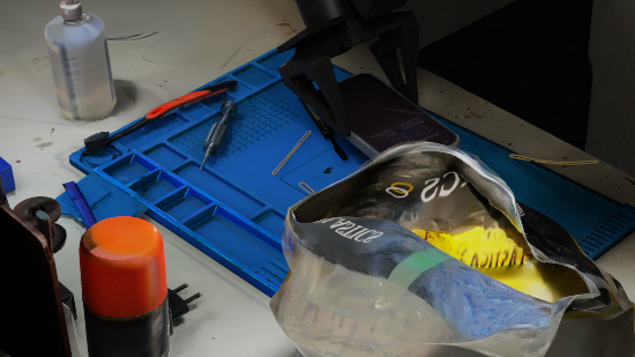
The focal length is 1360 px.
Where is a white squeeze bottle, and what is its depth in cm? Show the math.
Location: (87, 94)
Opposite edges: (72, 19), (89, 119)
Span in pixels = sqrt((89 - 72)^2 + (119 - 19)^2) = 101 px
Real span: about 10.3 cm
Distance from the camera = focal length * real span / span in pixels = 1360 * 10.3 / 101 = 138.7 cm
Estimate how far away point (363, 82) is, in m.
1.284
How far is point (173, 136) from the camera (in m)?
1.311
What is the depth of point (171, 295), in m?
1.097
